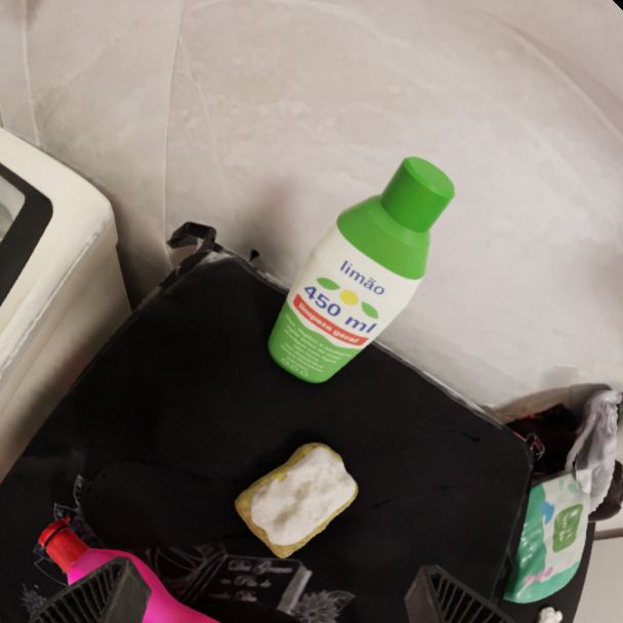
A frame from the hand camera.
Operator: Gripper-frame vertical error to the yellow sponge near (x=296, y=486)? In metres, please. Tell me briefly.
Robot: Move 0.08 metres down.
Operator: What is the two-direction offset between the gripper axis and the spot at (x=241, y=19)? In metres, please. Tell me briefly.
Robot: It's 0.05 metres left and 0.33 metres up.
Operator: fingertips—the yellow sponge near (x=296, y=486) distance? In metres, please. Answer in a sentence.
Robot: The yellow sponge near (x=296, y=486) is located 0.13 metres from the end effector's fingertips.
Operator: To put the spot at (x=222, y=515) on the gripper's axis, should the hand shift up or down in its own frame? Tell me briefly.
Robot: Move the gripper down.
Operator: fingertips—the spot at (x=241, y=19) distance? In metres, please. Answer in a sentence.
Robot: The spot at (x=241, y=19) is located 0.39 metres from the end effector's fingertips.
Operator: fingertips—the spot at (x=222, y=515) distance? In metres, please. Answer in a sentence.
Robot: The spot at (x=222, y=515) is located 0.15 metres from the end effector's fingertips.
